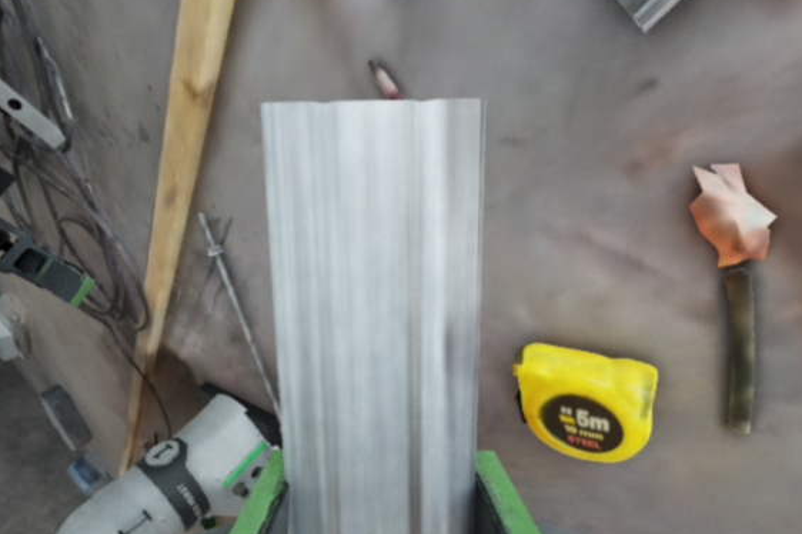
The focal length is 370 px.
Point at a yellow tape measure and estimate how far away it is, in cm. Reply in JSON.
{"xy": [561, 406], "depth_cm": 22.5}
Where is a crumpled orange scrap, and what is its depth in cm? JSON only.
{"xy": [722, 223], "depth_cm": 16.4}
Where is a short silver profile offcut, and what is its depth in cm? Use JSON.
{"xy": [394, 291], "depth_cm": 8.1}
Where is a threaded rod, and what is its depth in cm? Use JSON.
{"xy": [214, 253], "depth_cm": 40.3}
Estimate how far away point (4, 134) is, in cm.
58.6
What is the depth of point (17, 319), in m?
1.227
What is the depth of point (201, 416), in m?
0.548
